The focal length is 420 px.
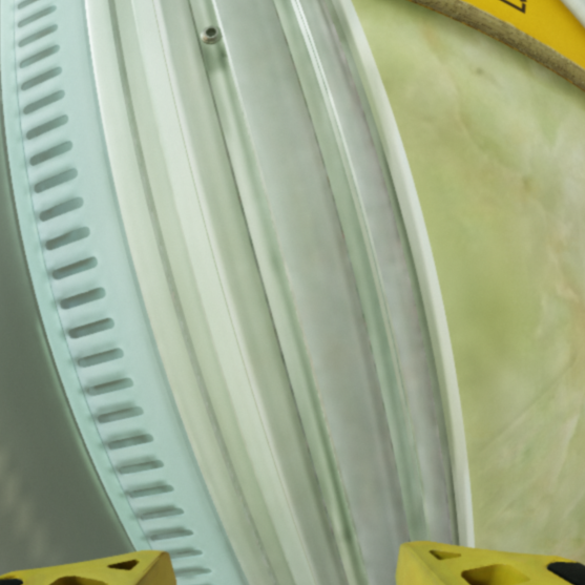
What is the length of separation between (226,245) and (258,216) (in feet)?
0.056

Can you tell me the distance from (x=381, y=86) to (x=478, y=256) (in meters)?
0.069

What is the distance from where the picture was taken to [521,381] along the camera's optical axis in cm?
14.4

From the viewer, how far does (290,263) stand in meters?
0.136

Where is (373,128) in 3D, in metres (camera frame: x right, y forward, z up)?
(0.032, 0.152, 0.064)

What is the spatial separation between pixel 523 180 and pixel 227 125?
4.41 inches

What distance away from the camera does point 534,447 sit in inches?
5.77

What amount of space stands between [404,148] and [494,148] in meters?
0.037

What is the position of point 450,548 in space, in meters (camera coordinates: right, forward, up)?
(0.033, 0.070, -0.053)

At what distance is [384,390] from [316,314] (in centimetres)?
4.2

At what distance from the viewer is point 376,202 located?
0.136m

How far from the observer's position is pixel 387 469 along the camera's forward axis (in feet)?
0.472

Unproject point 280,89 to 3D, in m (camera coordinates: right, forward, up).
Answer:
(-0.004, 0.131, 0.069)

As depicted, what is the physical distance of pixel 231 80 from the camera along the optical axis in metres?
0.138

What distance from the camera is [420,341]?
0.141 m

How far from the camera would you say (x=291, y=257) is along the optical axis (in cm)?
13.6

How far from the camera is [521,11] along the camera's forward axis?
12.0 centimetres

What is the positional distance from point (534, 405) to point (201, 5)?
0.208m
